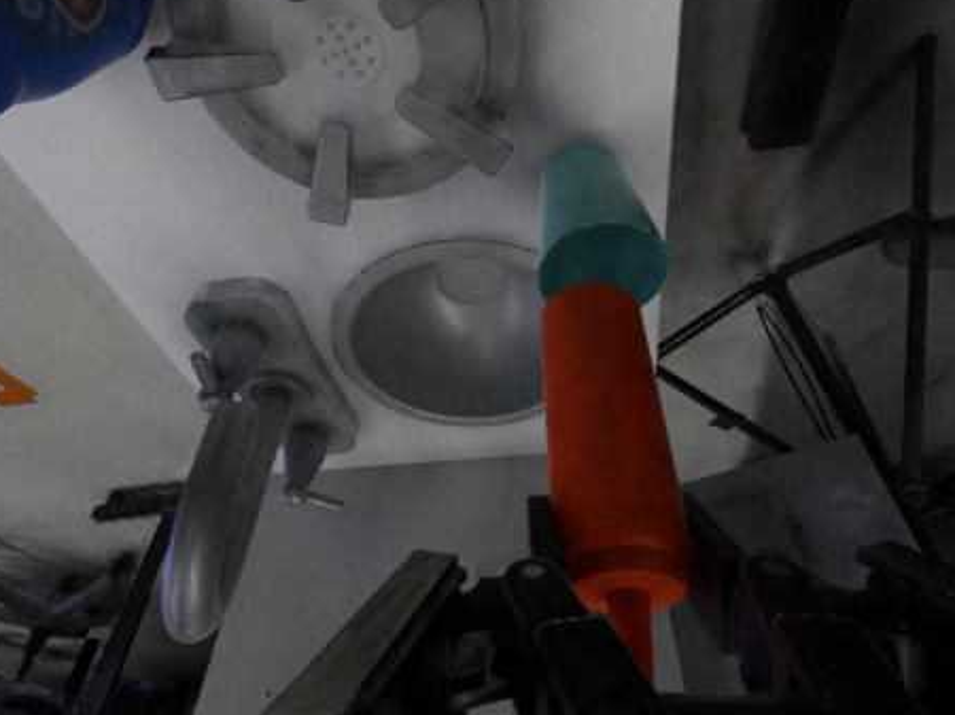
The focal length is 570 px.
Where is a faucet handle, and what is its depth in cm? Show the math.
Position in the image: (221, 382)
Edges: (199, 390), (262, 326)
Span in pixels = √((262 - 199)² + (390 - 326)²) = 90 px
True span ≈ 4.9 cm
Depth = focal length · true span / span in pixels = 570 · 4.9 / 90 = 31.0 cm
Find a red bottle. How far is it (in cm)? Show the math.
Position in the image: (603, 452)
Edges: (568, 288), (653, 658)
Span in pixels = √((653 - 568)² + (658 - 288)²) = 380 px
True span ≈ 10.4 cm
Depth = focal length · true span / span in pixels = 570 · 10.4 / 380 = 15.6 cm
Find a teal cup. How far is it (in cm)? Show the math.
Position in the image: (631, 251)
Edges: (539, 221), (655, 226)
Span in pixels = √((655 - 539)² + (226 - 221)²) = 116 px
True span ≈ 4.4 cm
Depth = focal length · true span / span in pixels = 570 · 4.4 / 116 = 21.6 cm
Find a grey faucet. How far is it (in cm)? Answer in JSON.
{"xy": [209, 586], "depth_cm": 21.4}
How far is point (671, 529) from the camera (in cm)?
13.1
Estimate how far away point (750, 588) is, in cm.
10.7
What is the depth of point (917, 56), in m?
0.631
